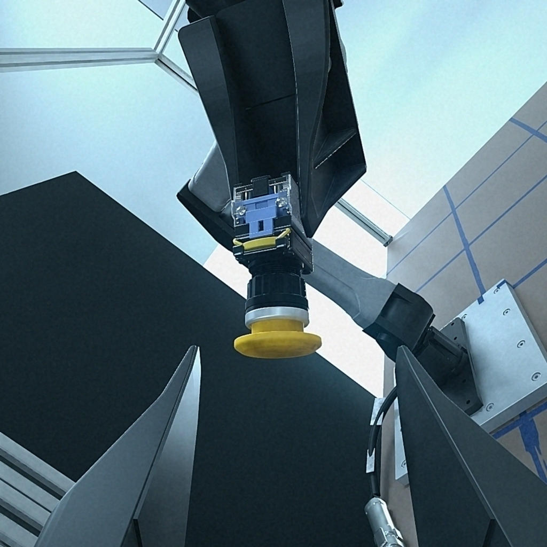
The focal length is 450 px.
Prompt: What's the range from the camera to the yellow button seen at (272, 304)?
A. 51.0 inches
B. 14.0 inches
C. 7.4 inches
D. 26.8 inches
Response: C

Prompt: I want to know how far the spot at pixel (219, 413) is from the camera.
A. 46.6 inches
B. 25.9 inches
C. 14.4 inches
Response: A

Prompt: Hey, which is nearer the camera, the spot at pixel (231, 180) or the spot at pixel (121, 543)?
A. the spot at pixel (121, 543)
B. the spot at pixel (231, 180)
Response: A

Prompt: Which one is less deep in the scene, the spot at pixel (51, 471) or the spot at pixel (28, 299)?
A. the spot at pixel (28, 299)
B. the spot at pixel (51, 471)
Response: B

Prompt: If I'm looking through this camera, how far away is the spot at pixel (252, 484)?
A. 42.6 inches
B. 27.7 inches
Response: A

